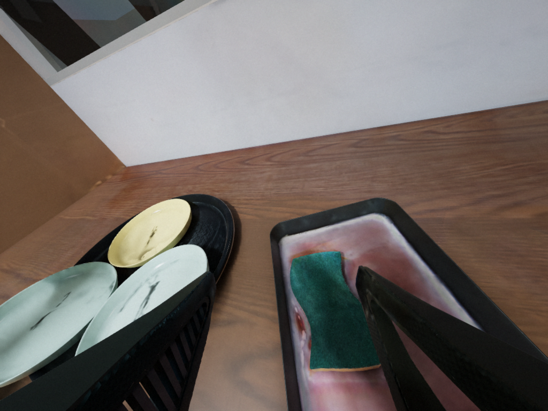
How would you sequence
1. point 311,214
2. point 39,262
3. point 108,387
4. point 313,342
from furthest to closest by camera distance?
point 39,262, point 311,214, point 313,342, point 108,387

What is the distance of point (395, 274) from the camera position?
0.691ft

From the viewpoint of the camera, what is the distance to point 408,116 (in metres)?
0.475

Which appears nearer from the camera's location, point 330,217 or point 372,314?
point 372,314

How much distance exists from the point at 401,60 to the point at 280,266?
531 mm

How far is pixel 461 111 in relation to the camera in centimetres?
44.1

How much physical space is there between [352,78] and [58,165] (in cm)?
107.4

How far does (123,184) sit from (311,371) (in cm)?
89.3

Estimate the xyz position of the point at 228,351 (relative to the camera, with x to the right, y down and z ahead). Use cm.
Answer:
(-5.5, 17.5, 20.9)

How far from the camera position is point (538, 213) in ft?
0.752

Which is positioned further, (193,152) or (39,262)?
(193,152)

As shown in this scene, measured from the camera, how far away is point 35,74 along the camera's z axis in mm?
630

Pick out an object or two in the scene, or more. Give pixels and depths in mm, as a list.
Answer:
- green sponge (345,343): 163 mm
- yellow dirty plate (126,250): 387 mm

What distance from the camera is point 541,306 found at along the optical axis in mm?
169

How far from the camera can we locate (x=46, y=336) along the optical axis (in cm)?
26.0

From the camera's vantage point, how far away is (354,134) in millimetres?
515

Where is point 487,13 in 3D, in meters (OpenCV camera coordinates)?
(0.406, -0.366, 0.332)

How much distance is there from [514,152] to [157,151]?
106.4cm
